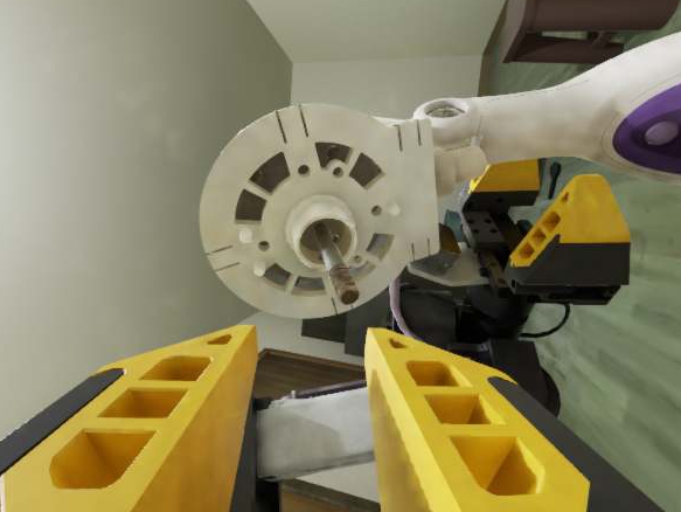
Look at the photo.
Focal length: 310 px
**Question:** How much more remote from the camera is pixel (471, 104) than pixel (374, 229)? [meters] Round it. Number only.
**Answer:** 0.03

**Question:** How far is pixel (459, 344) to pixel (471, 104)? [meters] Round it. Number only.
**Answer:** 0.20

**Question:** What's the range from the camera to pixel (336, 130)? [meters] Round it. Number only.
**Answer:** 0.14

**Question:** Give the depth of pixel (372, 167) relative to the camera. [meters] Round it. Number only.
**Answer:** 0.17

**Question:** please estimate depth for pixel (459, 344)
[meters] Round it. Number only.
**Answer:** 0.29

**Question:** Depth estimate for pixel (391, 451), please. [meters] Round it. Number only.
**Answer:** 0.07

